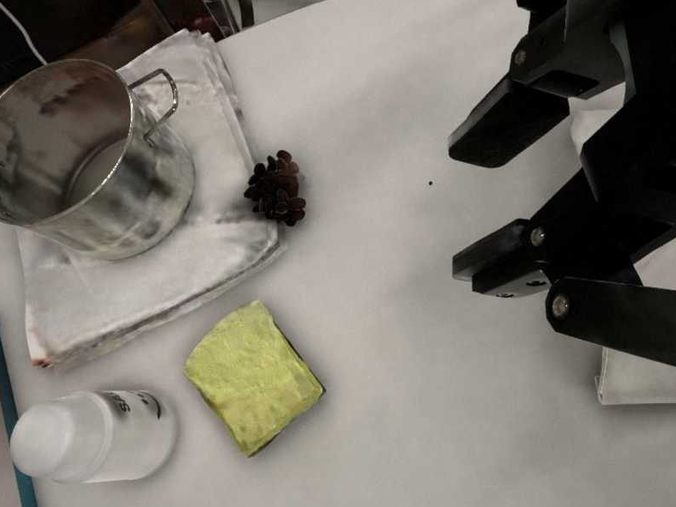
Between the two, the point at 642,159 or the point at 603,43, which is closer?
the point at 642,159

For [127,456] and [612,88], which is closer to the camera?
[127,456]

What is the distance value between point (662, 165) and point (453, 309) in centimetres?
17.2

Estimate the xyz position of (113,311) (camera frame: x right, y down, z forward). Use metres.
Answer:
(-0.126, 0.033, 0.295)

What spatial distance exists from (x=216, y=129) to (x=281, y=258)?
9.4cm

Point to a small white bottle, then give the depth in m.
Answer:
[51,431], 0.219 m

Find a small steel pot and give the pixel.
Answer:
[53, 151]

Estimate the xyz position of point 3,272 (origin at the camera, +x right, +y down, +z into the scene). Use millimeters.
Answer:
(-214, 12, 342)

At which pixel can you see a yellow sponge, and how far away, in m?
(267,373), 0.254 m

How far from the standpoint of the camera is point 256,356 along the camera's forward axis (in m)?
0.258

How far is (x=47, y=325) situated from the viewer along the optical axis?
0.302m

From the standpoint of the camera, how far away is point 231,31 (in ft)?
1.855

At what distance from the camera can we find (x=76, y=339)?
11.59 inches

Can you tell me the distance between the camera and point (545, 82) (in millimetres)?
133

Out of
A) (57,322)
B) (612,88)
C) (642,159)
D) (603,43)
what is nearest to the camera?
(642,159)

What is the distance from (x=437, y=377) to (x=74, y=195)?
25.0 cm

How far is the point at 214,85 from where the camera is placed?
0.334 metres

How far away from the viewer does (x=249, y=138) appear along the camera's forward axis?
324mm

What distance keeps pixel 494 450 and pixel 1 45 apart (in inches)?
25.79

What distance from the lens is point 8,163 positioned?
0.959ft
